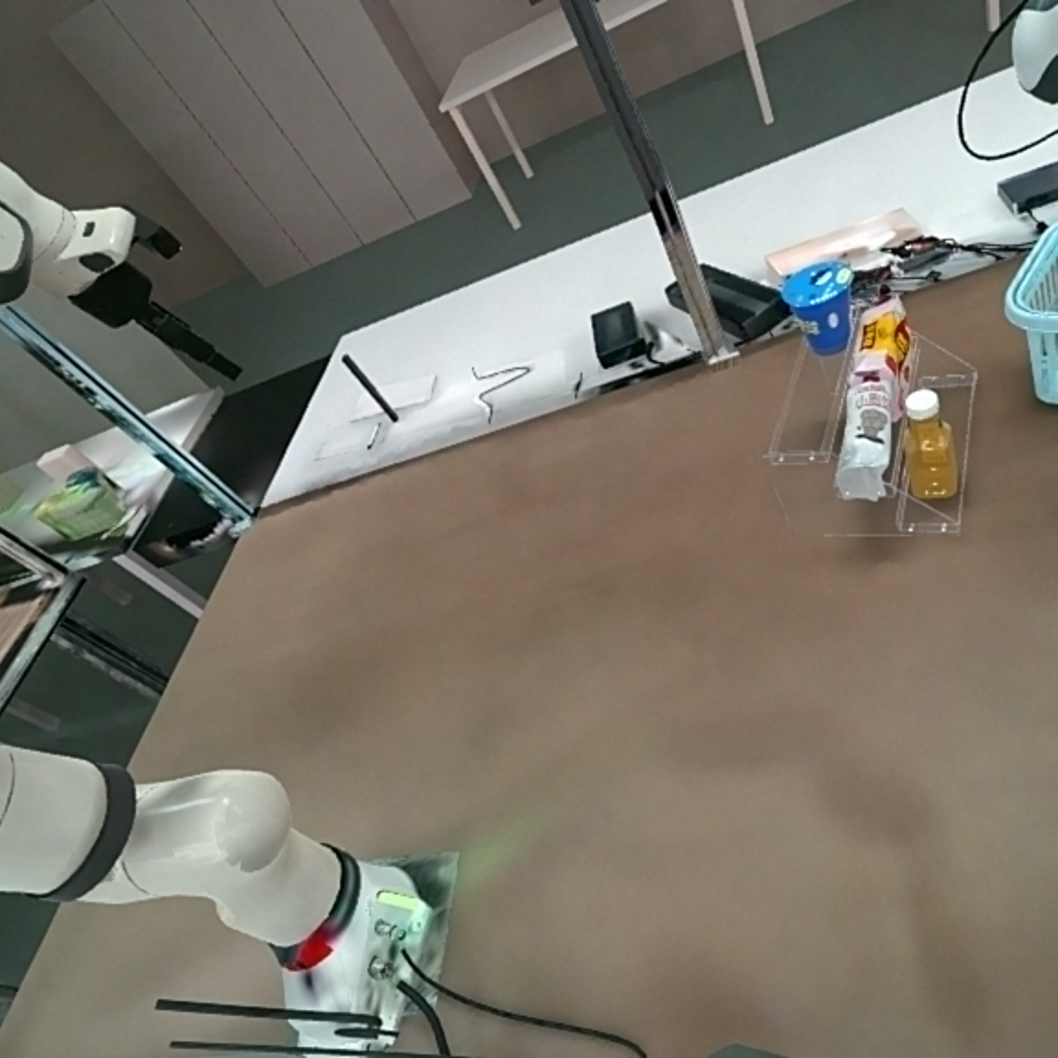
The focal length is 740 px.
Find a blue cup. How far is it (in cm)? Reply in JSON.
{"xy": [825, 303], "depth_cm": 102.8}
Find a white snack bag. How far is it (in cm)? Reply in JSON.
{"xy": [862, 406], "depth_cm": 98.5}
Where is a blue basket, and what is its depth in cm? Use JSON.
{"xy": [1053, 381], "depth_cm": 104.2}
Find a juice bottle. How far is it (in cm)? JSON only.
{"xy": [924, 443], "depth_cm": 98.6}
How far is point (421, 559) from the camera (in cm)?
145.5
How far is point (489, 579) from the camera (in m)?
1.337
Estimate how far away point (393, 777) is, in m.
1.135
